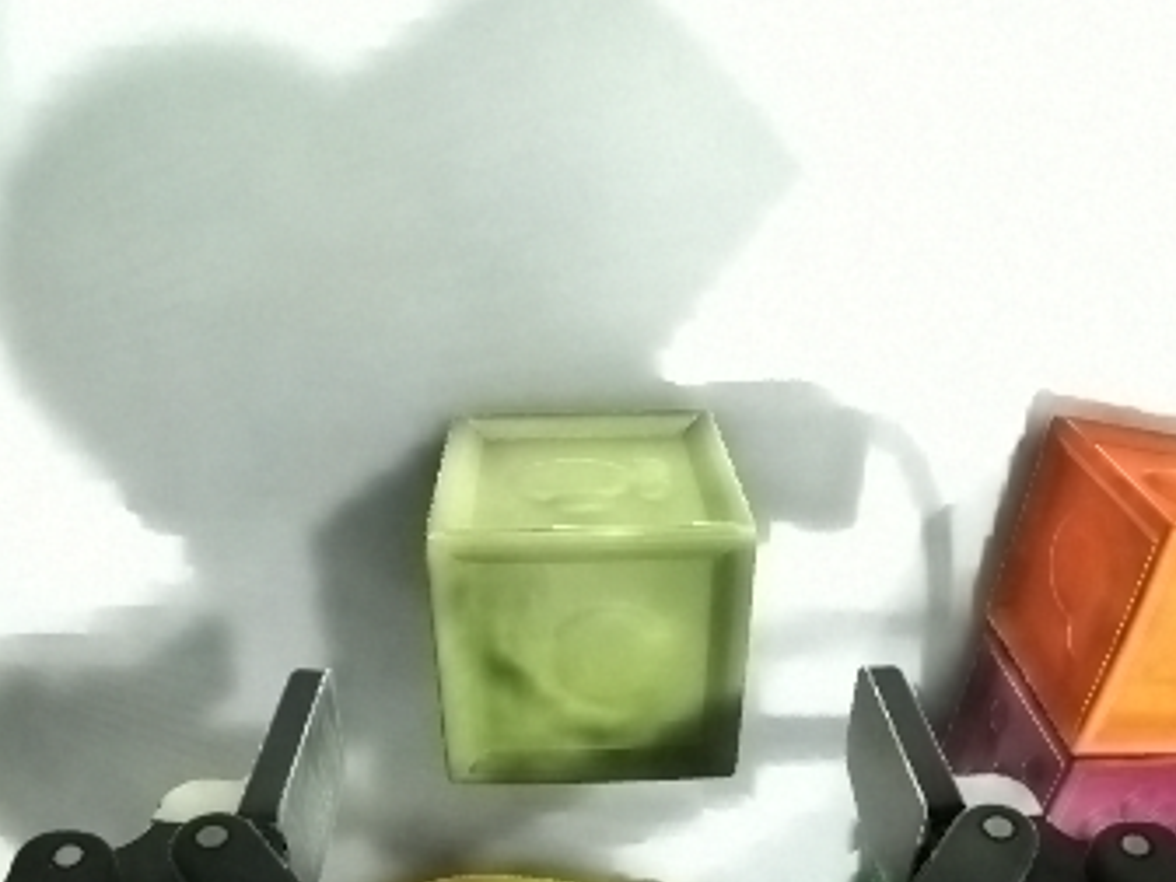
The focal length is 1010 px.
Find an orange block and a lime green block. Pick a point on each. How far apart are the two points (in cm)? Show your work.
Orange block: at (1135, 561), depth ≈ 17.5 cm
Lime green block: at (600, 582), depth ≈ 16.6 cm
Offset in the image plane ≈ 10.6 cm
Depth offset = 17.5 - 16.6 = 0.9 cm
Distance = √(offset in the image plane² + depth offset²) = √(10.6² + 0.9²) = 10.6 cm
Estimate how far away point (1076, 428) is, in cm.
20.1
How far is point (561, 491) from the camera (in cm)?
17.8
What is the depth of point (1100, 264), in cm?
19.7
